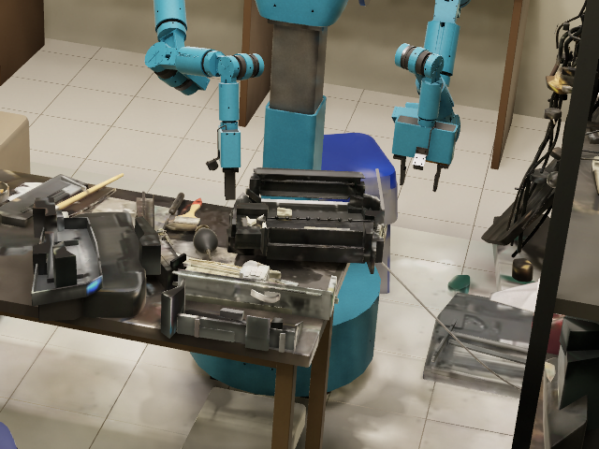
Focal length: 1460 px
Checking point (454,396) against the black printer frame component at (276,235), the farther from the camera turns out to be point (454,396).
The scene depth at the long grey rail at (271,296) is 326 cm.
Along the camera's viewing axis, point (308,282) is 340 cm out.
Between point (350,402) and point (224,215), the one lying at greater depth is point (350,402).
